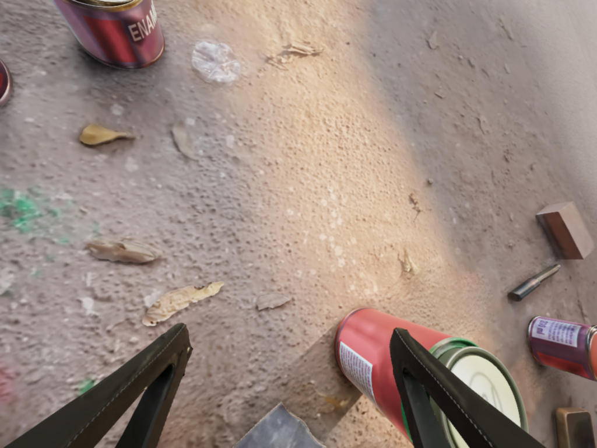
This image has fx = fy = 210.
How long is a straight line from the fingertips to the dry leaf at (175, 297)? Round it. Around 0.17 m, I'd say.
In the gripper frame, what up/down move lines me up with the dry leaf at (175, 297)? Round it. Move 0.07 m down.
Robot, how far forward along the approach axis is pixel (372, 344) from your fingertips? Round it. Around 0.07 m to go.
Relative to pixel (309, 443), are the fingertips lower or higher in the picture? In the picture, the fingertips appear higher than pixel (309, 443).
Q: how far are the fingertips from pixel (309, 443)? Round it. Approximately 0.22 m.
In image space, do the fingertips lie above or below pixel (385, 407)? The fingertips appear above pixel (385, 407) in the image.
